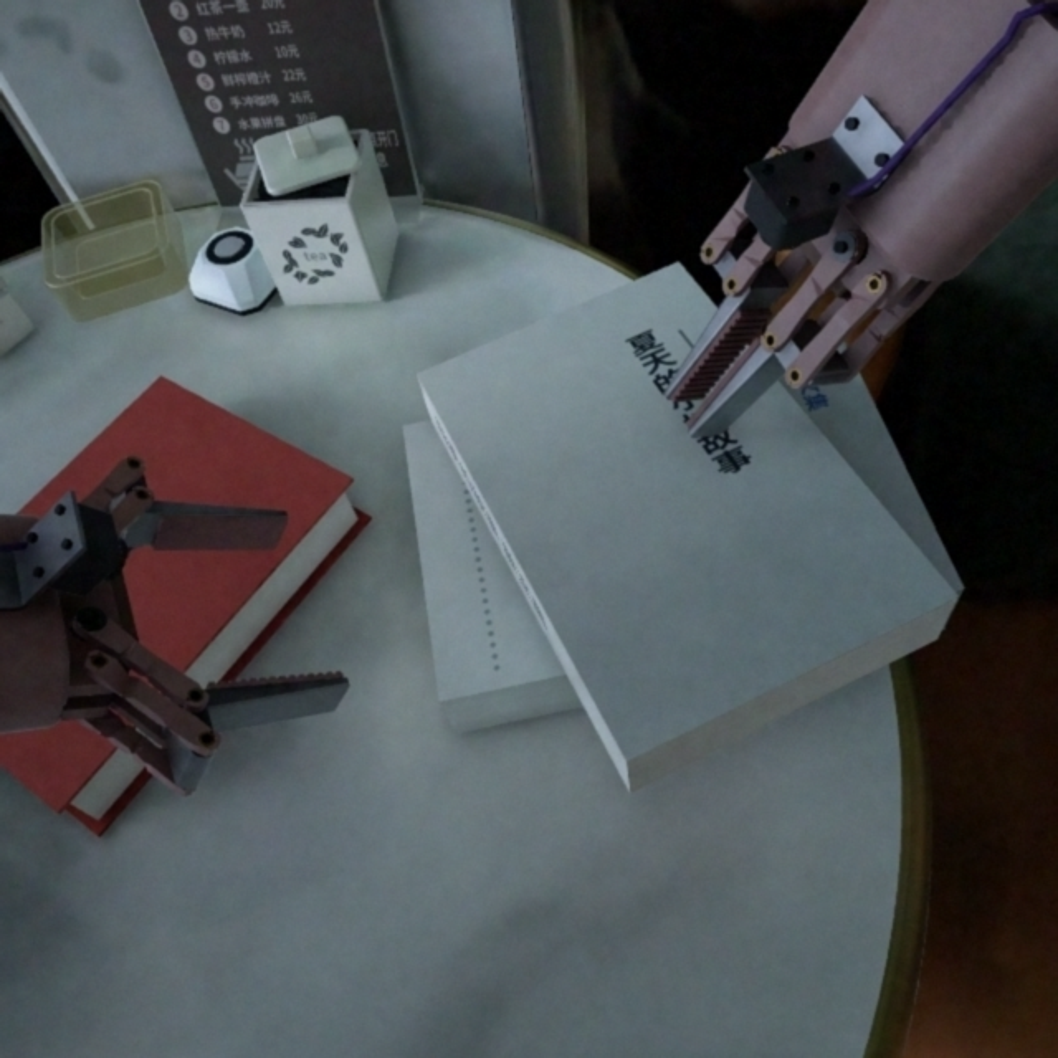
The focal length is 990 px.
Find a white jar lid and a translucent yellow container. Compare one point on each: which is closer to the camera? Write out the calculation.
White jar lid: pixel (285, 159), depth ≈ 61.2 cm
Translucent yellow container: pixel (101, 247), depth ≈ 71.7 cm
Compare the depths: 61.2 < 71.7
Answer: white jar lid
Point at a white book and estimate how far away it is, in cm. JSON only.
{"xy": [511, 647], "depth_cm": 46.6}
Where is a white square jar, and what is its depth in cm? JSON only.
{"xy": [298, 250], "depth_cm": 62.7}
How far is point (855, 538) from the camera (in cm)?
42.9
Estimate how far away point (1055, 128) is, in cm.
29.2
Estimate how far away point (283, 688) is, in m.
0.387
